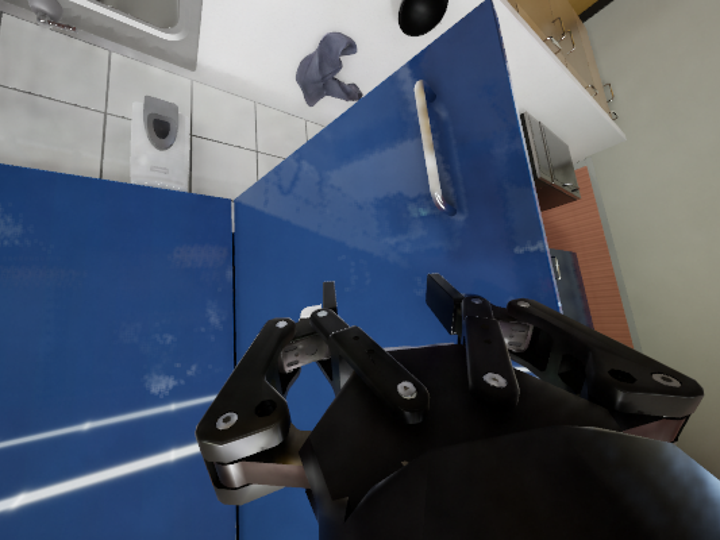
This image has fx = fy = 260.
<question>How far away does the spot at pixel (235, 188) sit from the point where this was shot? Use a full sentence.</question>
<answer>The z-distance from the camera to the spot at pixel (235, 188) is 832 mm.</answer>
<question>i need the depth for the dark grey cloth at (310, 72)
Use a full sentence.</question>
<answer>The dark grey cloth at (310, 72) lies at roughly 804 mm from the camera.</answer>
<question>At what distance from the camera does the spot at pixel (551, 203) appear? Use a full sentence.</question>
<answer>The z-distance from the camera to the spot at pixel (551, 203) is 1426 mm.</answer>
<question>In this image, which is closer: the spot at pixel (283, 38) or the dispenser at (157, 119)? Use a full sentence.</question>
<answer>Between the spot at pixel (283, 38) and the dispenser at (157, 119), the one more in the foreground is the dispenser at (157, 119).</answer>
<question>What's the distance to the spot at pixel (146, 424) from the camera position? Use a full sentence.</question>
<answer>The scene depth at the spot at pixel (146, 424) is 336 mm.</answer>
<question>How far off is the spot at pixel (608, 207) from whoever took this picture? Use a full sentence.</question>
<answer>The distance from the camera to the spot at pixel (608, 207) comes out to 1592 mm.</answer>
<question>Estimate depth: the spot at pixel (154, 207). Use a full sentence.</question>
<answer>The scene depth at the spot at pixel (154, 207) is 388 mm.</answer>
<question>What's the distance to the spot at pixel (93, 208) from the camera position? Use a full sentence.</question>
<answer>From where the picture was taken, the spot at pixel (93, 208) is about 343 mm away.</answer>
